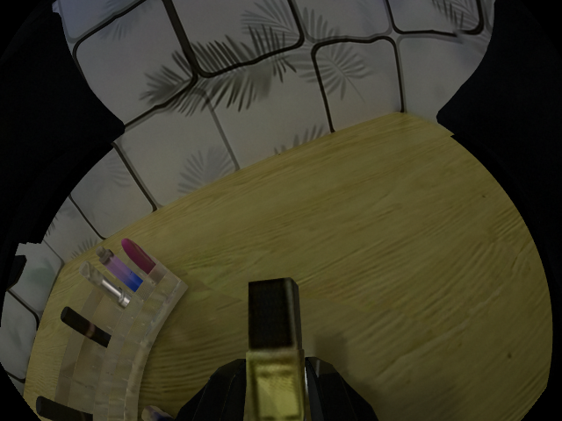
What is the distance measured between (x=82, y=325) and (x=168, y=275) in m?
0.12

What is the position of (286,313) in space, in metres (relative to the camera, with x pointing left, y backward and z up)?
(-0.002, -0.083, -0.042)

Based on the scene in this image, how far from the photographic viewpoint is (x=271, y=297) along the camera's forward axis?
8.8 centimetres

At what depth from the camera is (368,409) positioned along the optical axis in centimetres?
4.2

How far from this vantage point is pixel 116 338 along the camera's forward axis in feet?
0.54

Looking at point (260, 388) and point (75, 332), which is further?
point (75, 332)

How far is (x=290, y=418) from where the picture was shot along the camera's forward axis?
0.183ft

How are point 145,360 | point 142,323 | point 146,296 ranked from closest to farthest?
point 145,360 < point 142,323 < point 146,296

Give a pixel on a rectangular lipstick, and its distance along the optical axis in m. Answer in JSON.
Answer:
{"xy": [277, 299], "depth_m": 0.087}

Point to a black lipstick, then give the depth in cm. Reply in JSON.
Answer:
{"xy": [101, 337], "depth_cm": 15.2}

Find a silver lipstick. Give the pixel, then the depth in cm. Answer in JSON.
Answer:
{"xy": [108, 287], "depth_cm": 17.5}

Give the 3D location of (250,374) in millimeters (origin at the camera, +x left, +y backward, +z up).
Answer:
(12, -70, -65)

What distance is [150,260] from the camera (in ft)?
0.75

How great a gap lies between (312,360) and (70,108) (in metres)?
0.10

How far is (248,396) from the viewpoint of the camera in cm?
6.4

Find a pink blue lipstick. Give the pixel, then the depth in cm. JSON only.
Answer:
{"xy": [106, 258], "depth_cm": 17.9}

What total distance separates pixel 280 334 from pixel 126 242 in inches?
8.40

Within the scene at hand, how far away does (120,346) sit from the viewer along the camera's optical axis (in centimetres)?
16.5

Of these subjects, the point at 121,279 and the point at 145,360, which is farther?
the point at 121,279

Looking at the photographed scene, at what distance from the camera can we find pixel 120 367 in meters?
0.14
